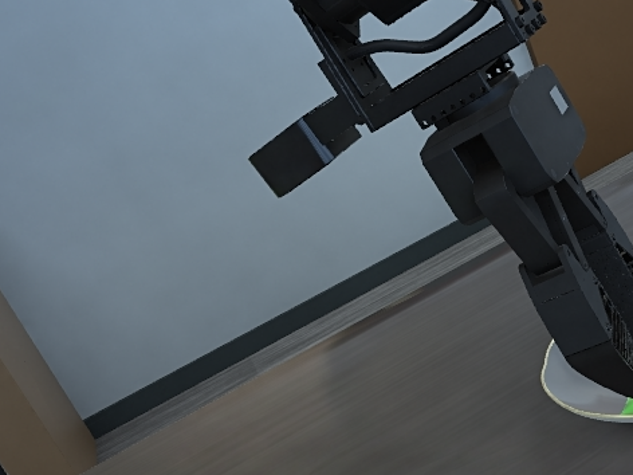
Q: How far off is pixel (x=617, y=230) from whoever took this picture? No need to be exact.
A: About 19 in.
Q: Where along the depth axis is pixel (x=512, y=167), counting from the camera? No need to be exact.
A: About 17 in.
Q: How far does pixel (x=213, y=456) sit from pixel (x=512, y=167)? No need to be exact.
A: About 17 in.
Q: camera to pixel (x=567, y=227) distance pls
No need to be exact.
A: About 17 in.
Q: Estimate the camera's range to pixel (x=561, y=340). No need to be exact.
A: About 17 in.
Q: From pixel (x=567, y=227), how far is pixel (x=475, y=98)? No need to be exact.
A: About 3 in.
